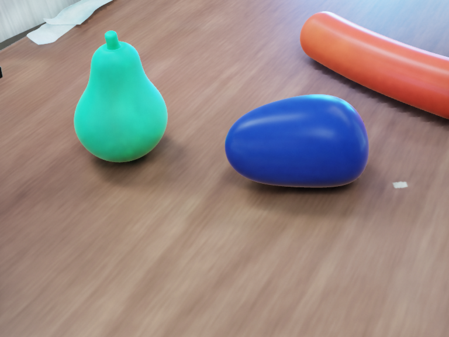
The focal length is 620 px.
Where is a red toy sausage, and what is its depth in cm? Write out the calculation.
Pixel: (321, 41)
Endpoints: (369, 88), (389, 38)
Size in the image = √((389 - 369)² + (88 - 38)²) = 54 px
True size ≈ 2.6 cm
Depth = focal length · true size / size in the image = 620 · 2.6 / 54 = 29.9 cm
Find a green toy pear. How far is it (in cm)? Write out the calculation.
Pixel: (112, 120)
Endpoints: (107, 160), (140, 58)
Size in the image = √((140 - 107)² + (160 - 58)²) = 107 px
True size ≈ 4.7 cm
Depth = focal length · true size / size in the image = 620 · 4.7 / 107 = 27.2 cm
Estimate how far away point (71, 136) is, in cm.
30.5
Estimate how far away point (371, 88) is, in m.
0.315
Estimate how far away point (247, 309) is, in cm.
20.8
